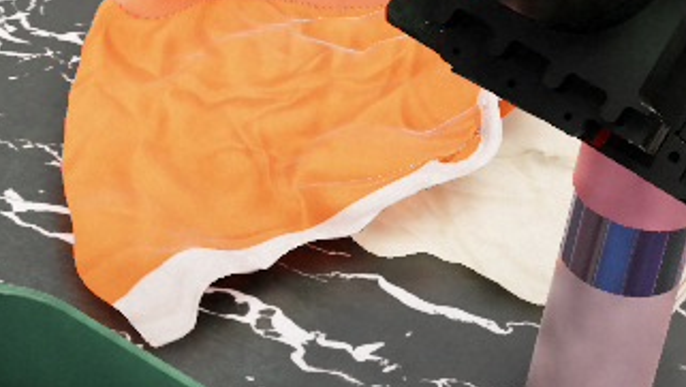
1. Give the depth of the orange cloth at (246, 144) relative to the camera. Report lengths in mm.
About 974 mm.
2. What distance is the spot at pixel (334, 174) from the camera at? Report lengths in mm.
About 967 mm.
3. Estimate the distance that separates the spot at pixel (1, 142) and the orange cloth at (246, 144). Report lengths in mm.
About 89 mm.
4. Is the spot at pixel (539, 281) out past 500 mm from the camera? Yes or no?
Yes.
